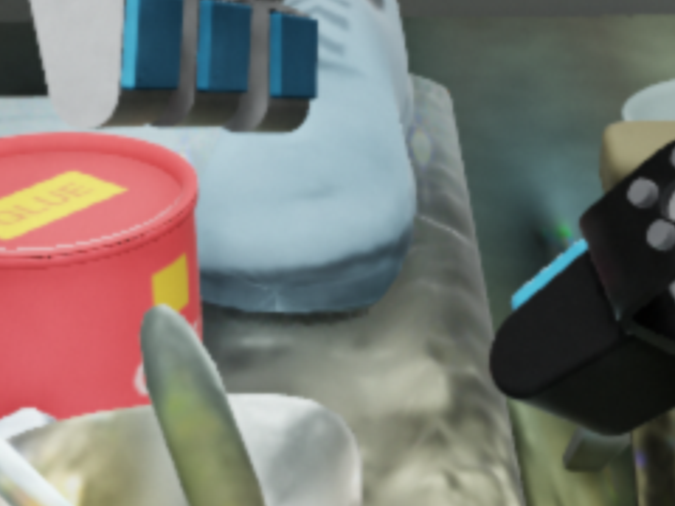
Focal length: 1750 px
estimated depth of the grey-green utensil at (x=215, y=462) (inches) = 14.4
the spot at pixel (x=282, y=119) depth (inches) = 15.4
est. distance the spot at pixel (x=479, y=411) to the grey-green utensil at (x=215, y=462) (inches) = 9.6
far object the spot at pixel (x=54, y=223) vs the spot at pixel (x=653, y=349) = spot at pixel (x=54, y=223)
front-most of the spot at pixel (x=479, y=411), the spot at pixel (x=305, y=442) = spot at pixel (x=305, y=442)
